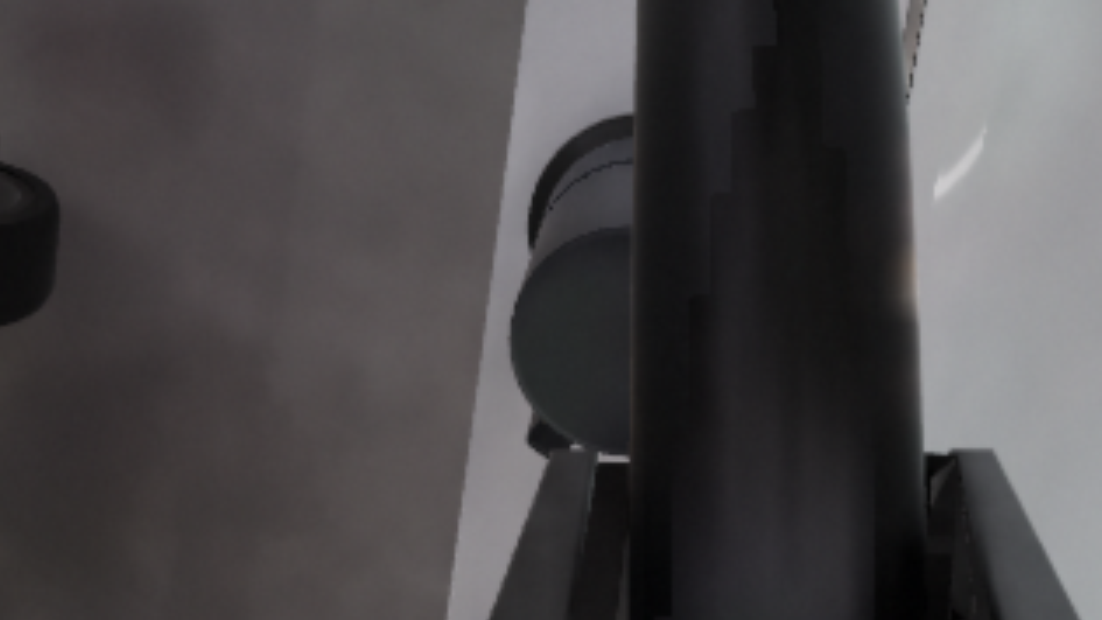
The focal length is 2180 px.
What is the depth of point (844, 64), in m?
0.173
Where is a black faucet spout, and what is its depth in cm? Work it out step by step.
Position in the image: (732, 548)
Edge pixels: (629, 260), (915, 260)
Apparent size = 915 − 629 = 286 px
Real size ≈ 2.2 cm
Depth = focal length × real size ÷ apparent size = 2180 × 2.2 ÷ 286 = 16.8 cm
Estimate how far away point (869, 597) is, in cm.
15.9
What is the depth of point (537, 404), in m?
0.357
